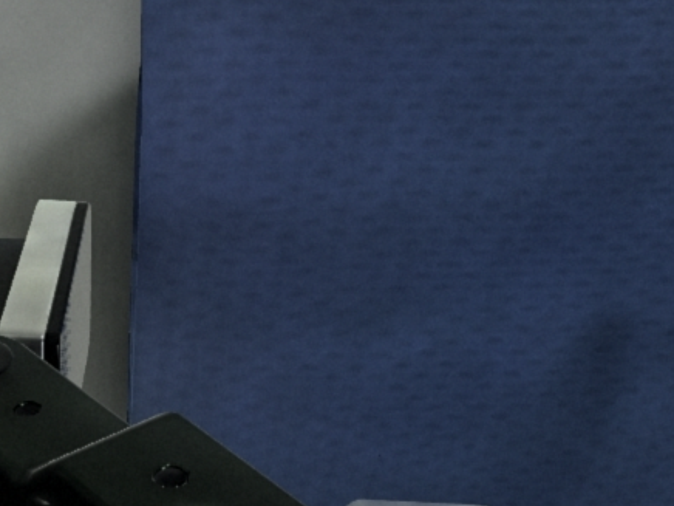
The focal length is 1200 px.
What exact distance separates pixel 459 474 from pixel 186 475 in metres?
0.109

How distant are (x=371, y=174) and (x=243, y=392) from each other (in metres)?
0.040

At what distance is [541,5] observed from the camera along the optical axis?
0.150m

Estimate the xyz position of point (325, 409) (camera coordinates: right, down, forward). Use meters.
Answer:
(-0.002, 0.023, 0.179)

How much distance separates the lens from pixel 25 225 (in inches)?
7.16

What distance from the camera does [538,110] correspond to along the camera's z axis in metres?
0.158

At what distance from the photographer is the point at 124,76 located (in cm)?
17.4

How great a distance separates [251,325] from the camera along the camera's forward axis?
0.168m

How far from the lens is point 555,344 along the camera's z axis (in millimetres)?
180

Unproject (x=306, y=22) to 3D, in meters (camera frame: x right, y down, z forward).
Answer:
(-0.004, -0.027, 0.143)

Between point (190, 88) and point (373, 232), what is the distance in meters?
0.035

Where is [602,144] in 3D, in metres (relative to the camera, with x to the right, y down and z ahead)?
(0.035, -0.014, 0.163)

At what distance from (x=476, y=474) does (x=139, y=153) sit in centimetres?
7.9

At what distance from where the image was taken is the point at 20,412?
0.103 m

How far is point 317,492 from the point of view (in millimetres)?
191

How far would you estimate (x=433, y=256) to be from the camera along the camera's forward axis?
16.7 centimetres
